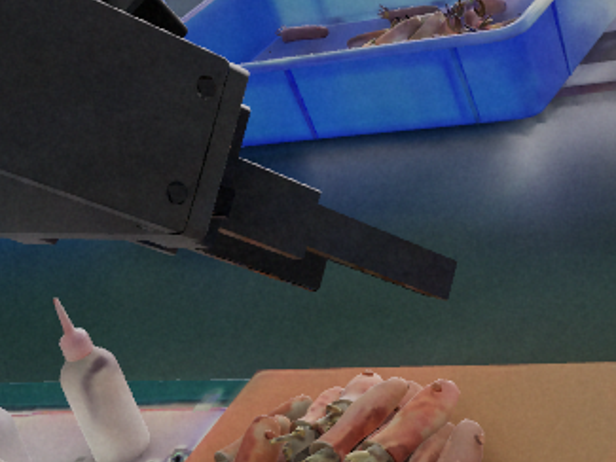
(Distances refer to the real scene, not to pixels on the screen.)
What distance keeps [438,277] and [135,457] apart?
422mm

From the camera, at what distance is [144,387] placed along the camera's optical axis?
88.7cm

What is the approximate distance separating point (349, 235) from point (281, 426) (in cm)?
34.1

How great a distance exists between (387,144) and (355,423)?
479mm

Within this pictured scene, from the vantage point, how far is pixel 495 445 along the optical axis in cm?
68.8

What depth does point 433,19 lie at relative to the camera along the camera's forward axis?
4.135 feet

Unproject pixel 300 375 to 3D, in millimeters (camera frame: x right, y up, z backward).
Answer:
(-4, -83, -819)

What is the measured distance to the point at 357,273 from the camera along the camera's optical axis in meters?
0.956

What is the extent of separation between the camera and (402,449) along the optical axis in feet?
2.179

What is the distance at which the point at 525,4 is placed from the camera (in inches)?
50.59

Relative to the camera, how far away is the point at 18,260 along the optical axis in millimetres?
1203

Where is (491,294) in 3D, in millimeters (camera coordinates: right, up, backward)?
(112, -39, -865)

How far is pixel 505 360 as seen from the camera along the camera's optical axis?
2.599 feet

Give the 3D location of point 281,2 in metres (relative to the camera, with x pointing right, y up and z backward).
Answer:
(-0.026, 0.229, -1.465)

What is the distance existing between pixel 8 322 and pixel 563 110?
448mm

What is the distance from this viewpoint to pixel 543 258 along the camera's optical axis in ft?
2.892
